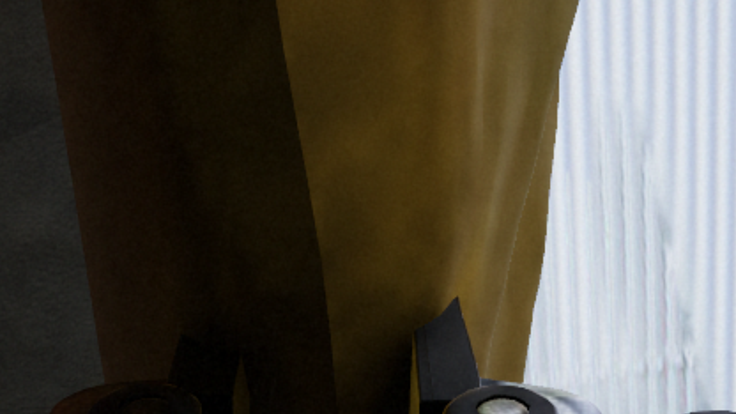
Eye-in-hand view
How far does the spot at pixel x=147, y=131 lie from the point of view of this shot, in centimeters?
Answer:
14.2 centimeters
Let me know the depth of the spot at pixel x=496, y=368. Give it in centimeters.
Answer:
22.2 centimeters
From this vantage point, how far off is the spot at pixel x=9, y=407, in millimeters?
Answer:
775 millimeters
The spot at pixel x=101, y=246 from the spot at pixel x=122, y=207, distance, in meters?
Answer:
0.028 meters
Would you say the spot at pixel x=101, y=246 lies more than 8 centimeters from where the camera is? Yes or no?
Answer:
Yes
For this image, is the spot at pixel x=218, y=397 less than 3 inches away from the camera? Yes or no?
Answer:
No
